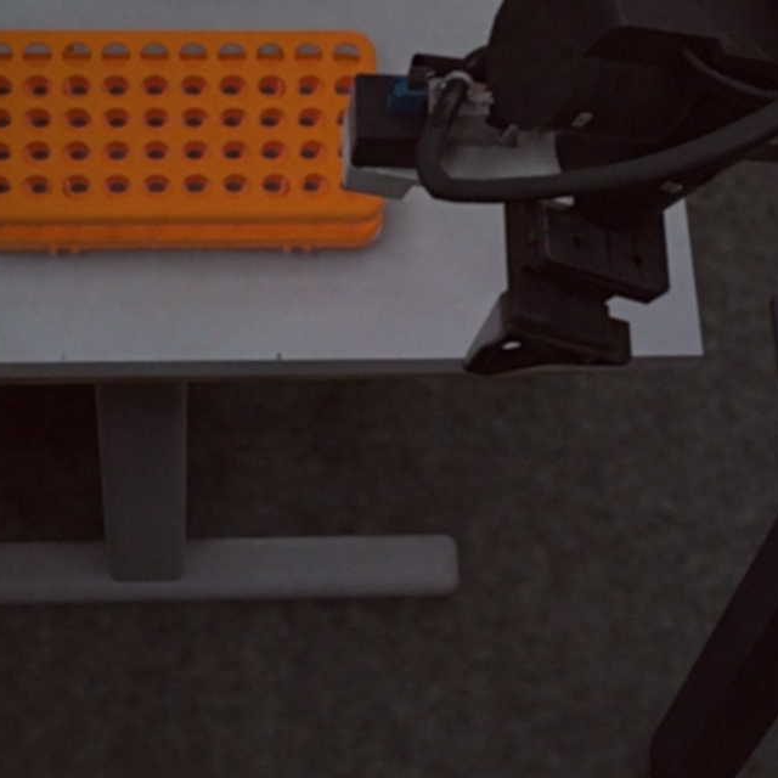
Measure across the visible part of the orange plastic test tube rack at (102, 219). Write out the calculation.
Real size ≈ 13.3 cm
Edge pixels: (174, 250), (175, 30)
Size in the image = sqrt((175 - 174)^2 + (250 - 30)^2) = 220 px
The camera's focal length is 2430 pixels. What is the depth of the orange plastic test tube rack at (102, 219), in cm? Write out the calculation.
Distance = focal length * real size / size in the image = 2430 * 13.3 / 220 = 146.9 cm
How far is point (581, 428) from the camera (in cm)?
205.0
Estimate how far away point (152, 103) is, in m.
1.405
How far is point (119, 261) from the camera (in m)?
1.409
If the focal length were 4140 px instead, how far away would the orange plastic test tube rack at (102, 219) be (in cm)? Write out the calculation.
Distance = focal length * real size / size in the image = 4140 * 13.3 / 220 = 250.3 cm
